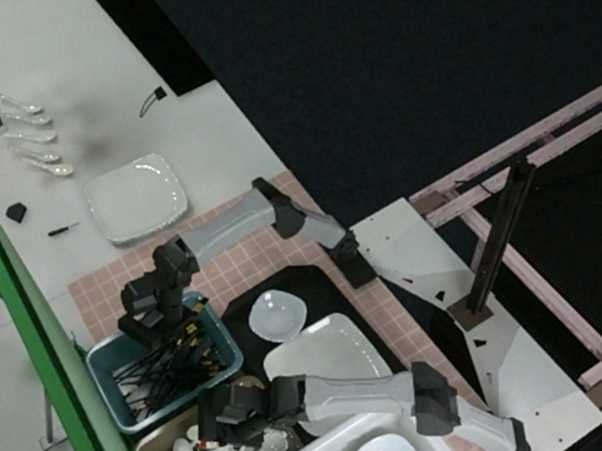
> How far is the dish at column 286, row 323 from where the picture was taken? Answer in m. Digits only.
1.70
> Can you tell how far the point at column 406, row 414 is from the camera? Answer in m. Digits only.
1.21
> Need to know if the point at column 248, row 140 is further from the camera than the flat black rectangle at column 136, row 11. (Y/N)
N.
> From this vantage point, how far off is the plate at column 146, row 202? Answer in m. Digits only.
1.91
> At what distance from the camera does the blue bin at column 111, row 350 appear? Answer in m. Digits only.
1.61
